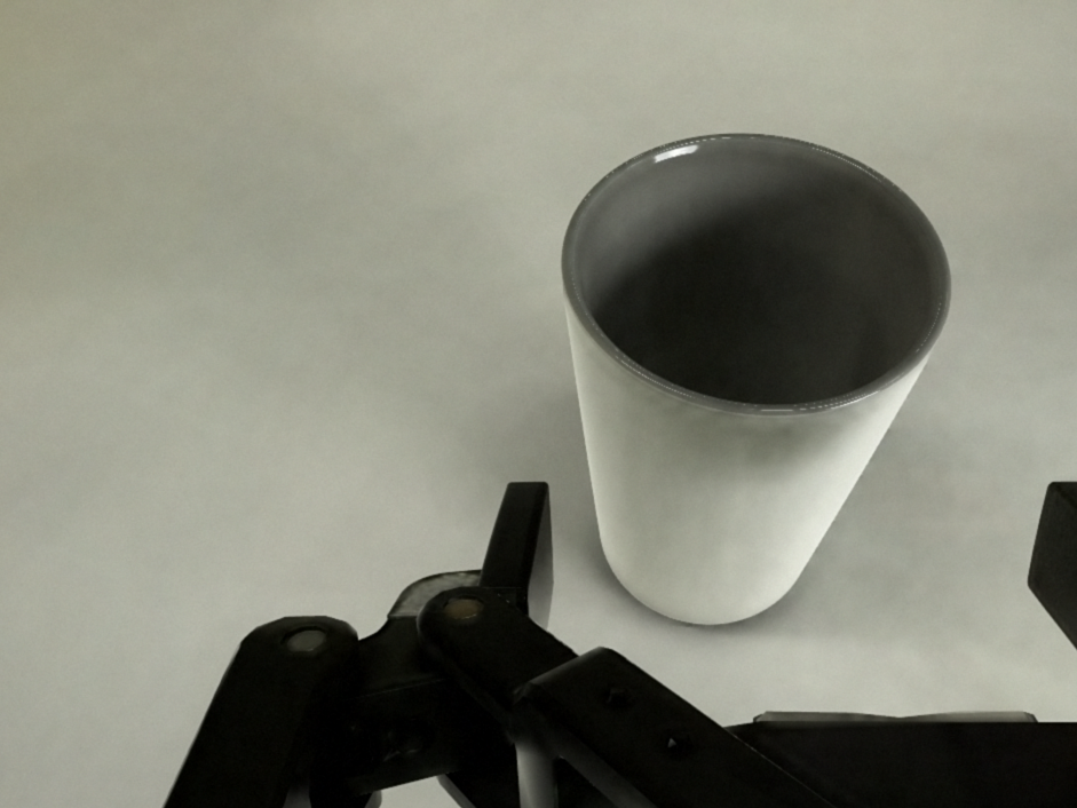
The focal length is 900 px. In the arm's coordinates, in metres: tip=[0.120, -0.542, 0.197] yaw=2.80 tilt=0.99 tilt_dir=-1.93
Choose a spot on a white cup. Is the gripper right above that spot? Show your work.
White cup: pixel (783, 338)
Where the gripper would land: (715, 698)
Error right in the picture ≈ 0.018 m
Error up in the picture ≈ 0.085 m
Picture right, in the arm's axes = (cos(yaw), sin(yaw)) = (cos(2.80), sin(2.80)) = (-0.942, 0.335)
Picture up, in the arm's axes = (-sin(yaw), cos(yaw)) = (-0.335, -0.942)
Move = error right × picture right + error up × picture up = 0.018 × (-0.942, 0.335) + 0.085 × (-0.335, -0.942) = (-0.045, -0.074) m
New position = tip + move = (0.120, -0.542) + (-0.045, -0.074) = (0.075, -0.616) m
Distance to move = √((-0.045)² + (-0.074)²) = 0.087 m
Lined up (within 0.02 m)? 0.087 ≥ 0.02, so no
